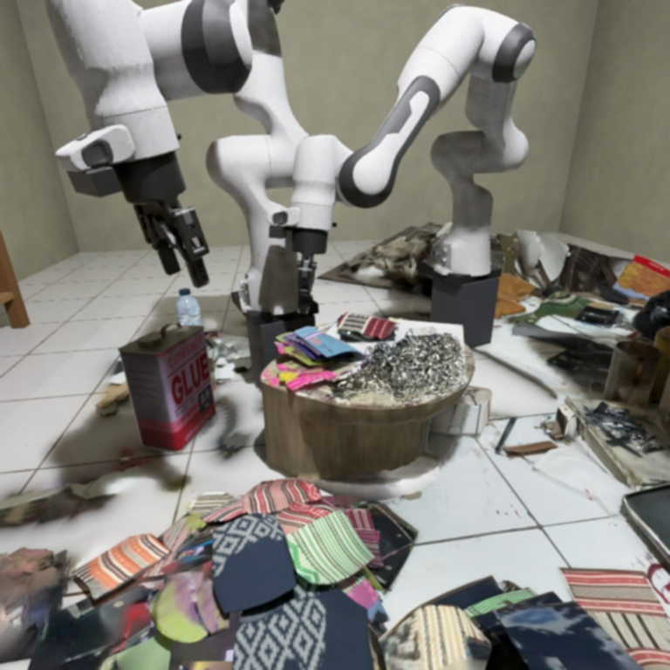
### Estimate depth: the glue tin @ (163,379).
848 mm

### Can you tell me which is farther away, pixel (339,276) or pixel (187,430)?
pixel (339,276)

### Not the pixel distance, the real one: how far is the glue tin @ (163,379) from the grimy brown cylindrical container @ (629,387)?
1018 mm

### How far is the grimy brown cylindrical container @ (629,387) from where the picture was taken?
986 mm

### What depth does the camera see pixel (576,297) at?
1670 mm

### How far off is pixel (187,430) from pixel (368,260)?
1361 mm

